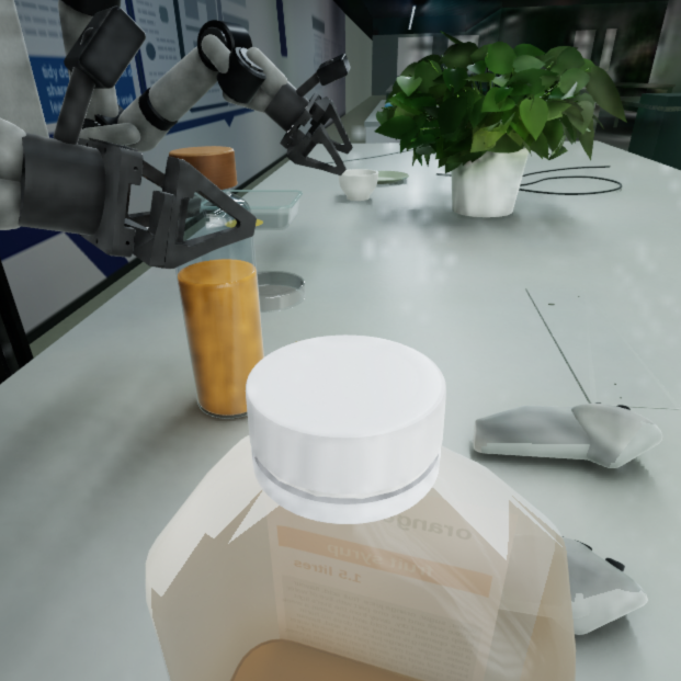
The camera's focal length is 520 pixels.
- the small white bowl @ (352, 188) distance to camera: 126 cm
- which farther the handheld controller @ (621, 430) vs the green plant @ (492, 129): the green plant
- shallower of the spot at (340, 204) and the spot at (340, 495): the spot at (340, 495)
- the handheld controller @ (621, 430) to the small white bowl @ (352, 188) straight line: 99 cm
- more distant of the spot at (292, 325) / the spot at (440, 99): the spot at (440, 99)
